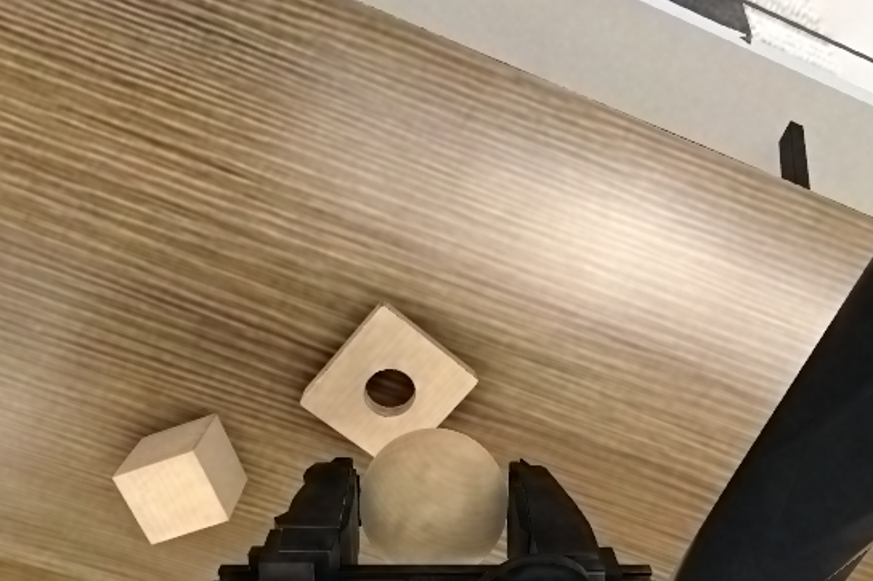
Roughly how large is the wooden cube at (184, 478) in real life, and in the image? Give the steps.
Physical size ≈ 4.0 cm
Edges: (128, 506), (235, 455)
Size in the image = √((235 − 128)² + (506 − 455)²) = 119 px
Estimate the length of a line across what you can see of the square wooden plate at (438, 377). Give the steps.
Physical size ≈ 4.8 cm
Edges: (346, 437), (432, 337)
Size in the image = √((432 − 346)² + (437 − 337)²) = 132 px
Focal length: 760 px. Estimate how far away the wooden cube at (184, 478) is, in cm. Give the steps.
Distance from the camera = focal length × physical size ÷ size in the image = 760 × 4.0 ÷ 119 = 25.5 cm
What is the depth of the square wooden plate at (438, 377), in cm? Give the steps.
Distance from the camera = focal length × physical size ÷ size in the image = 760 × 4.8 ÷ 132 = 27.6 cm
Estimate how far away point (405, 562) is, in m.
0.201
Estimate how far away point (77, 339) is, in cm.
26.6
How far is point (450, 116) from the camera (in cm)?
23.8
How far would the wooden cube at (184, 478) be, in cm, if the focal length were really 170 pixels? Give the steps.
Distance from the camera = focal length × physical size ÷ size in the image = 170 × 4.0 ÷ 119 = 5.7 cm
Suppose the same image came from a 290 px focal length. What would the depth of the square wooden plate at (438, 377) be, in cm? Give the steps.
Distance from the camera = focal length × physical size ÷ size in the image = 290 × 4.8 ÷ 132 = 10.5 cm
